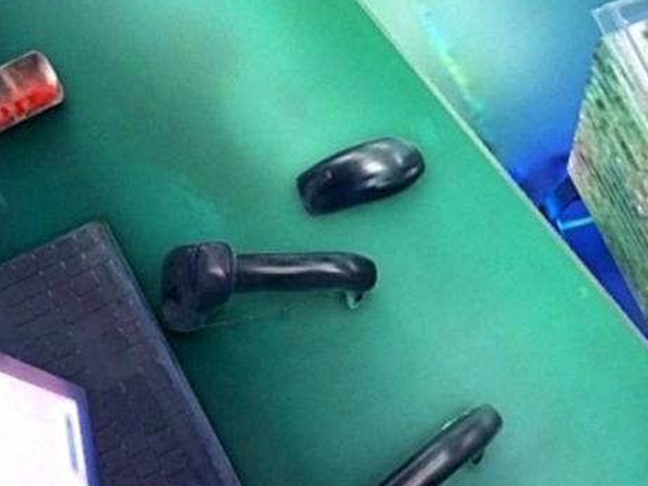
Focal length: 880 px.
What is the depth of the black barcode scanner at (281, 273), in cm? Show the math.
Real span ≈ 17.4 cm
Opposite edges: (161, 291), (373, 260)
Apparent span = √((373 − 161)² + (291 − 260)²) = 214 px
Distance from the camera = focal length × real span ÷ apparent span = 880 × 17.4 ÷ 214 = 71.6 cm
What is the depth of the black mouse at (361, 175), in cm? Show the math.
Real span ≈ 11.5 cm
Opposite edges: (299, 196), (422, 155)
Apparent span = √((422 − 299)² + (196 − 155)²) = 130 px
Distance from the camera = focal length × real span ÷ apparent span = 880 × 11.5 ÷ 130 = 77.8 cm
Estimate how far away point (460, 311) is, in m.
0.744
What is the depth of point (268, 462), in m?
0.708
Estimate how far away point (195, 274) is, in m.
0.678
